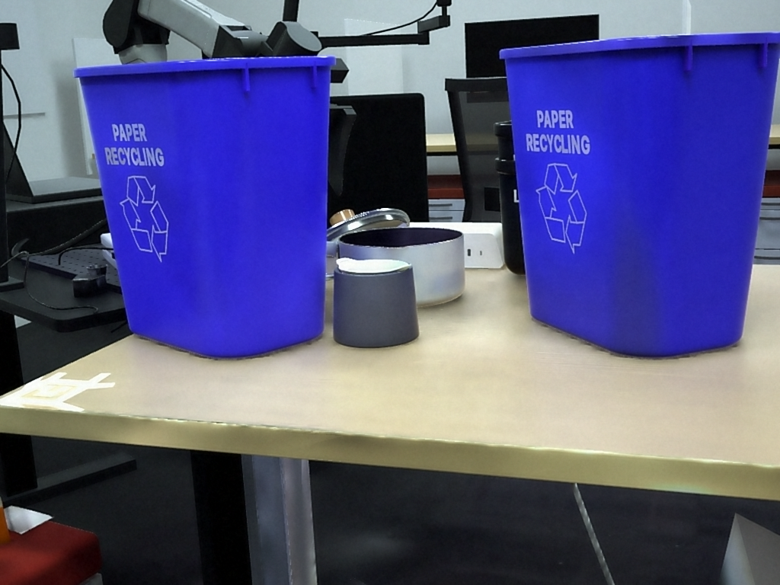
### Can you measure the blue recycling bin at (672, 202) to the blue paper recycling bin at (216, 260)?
0.448 meters

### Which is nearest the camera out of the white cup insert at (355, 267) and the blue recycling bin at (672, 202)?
The blue recycling bin

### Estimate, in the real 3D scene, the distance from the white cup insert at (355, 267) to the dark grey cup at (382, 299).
0.077 meters

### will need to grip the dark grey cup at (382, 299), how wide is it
0.090 meters

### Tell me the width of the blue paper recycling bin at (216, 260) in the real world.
0.257 meters

